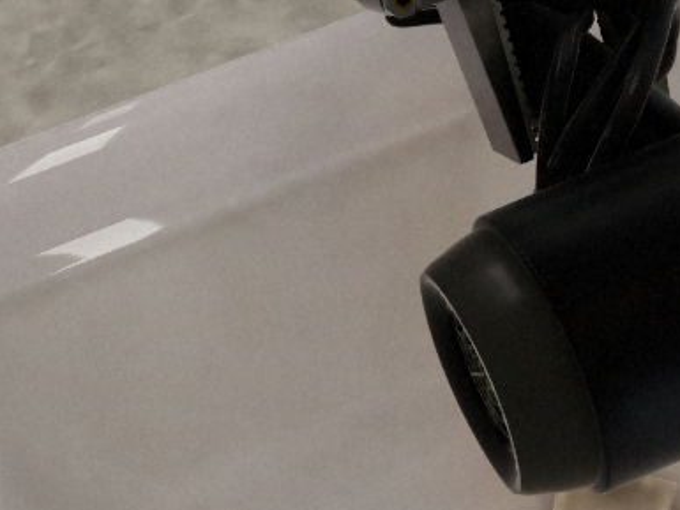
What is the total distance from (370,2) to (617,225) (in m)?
0.12

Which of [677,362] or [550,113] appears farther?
[550,113]

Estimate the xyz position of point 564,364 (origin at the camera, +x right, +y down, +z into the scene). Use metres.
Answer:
(0.049, 0.024, 0.251)

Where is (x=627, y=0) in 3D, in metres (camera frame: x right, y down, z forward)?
(0.084, -0.074, 0.336)

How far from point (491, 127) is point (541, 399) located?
135mm

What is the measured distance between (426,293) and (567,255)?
0.154 ft

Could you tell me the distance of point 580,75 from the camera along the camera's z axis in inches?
13.17

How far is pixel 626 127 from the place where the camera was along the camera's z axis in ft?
0.96

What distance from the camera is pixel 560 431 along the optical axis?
25.5cm

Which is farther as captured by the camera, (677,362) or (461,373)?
(461,373)

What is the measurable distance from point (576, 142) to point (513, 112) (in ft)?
0.13

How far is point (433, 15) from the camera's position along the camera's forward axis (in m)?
0.39

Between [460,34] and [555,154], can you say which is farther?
[460,34]

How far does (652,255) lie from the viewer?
254 millimetres

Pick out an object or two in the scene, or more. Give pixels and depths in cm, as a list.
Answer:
- black cord (569, 143): 31.3 cm

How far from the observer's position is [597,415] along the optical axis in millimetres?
252

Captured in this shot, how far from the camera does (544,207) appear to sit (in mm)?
272

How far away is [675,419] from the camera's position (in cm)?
25.8
